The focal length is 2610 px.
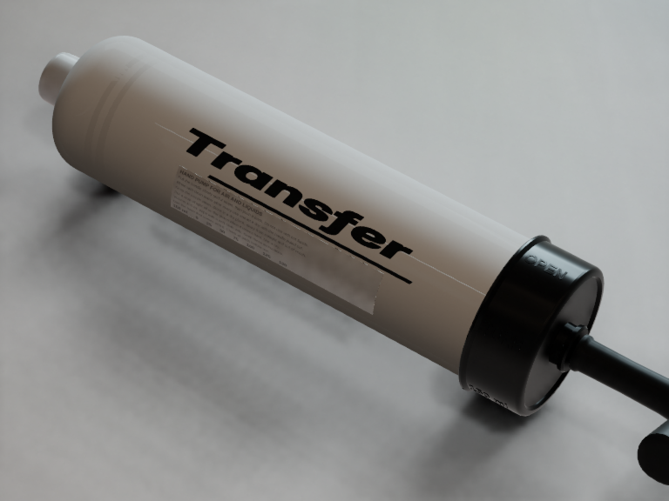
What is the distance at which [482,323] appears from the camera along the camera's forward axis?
1.874 ft

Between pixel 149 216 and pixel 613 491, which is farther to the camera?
pixel 149 216

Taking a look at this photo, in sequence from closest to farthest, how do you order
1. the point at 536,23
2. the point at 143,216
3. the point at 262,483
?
the point at 262,483
the point at 143,216
the point at 536,23

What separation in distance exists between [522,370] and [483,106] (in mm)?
134

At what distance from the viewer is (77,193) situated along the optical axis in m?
0.627

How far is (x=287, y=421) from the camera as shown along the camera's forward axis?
0.578 metres

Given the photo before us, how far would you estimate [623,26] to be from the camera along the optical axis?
0.729m

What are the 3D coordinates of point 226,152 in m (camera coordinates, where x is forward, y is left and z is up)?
(0.597, 0.025, 0.022)

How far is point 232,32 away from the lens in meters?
0.692

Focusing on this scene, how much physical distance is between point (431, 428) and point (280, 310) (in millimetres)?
48

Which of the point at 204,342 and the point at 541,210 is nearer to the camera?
the point at 204,342

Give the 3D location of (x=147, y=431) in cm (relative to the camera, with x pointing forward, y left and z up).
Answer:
(56.7, 4.1, -3.9)

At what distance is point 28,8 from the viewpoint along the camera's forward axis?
2.243 feet

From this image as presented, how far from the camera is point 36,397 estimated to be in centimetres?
56.9

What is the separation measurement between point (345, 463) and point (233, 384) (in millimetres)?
33

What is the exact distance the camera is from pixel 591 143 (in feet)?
2.238

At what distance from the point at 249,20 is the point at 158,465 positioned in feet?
0.577
